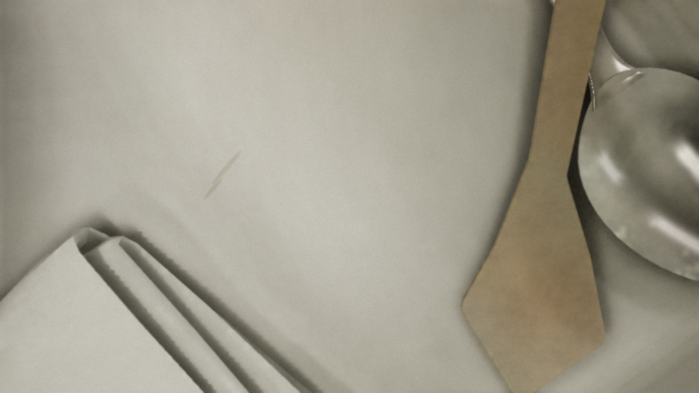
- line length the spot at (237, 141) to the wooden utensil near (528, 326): 88 millimeters
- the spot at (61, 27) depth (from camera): 187 millimeters
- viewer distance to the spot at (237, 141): 193 millimeters
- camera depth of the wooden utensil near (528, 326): 200 millimeters
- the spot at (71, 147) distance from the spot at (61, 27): 29 millimeters
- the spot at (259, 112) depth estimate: 192 millimeters
